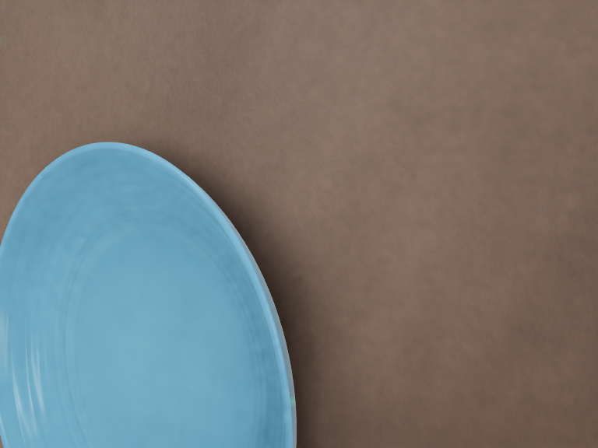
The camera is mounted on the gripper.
Identify the one closer to the camera: pixel (x=505, y=212) or pixel (x=154, y=173).
pixel (x=505, y=212)

Estimate the distance between the camera and pixel (x=175, y=381). [mm] Digits only.
256

Depth of pixel (x=494, y=74) from the viewer? [mm] Digits only.
173

whats closer to the camera pixel (x=353, y=116) or pixel (x=59, y=184)
pixel (x=353, y=116)

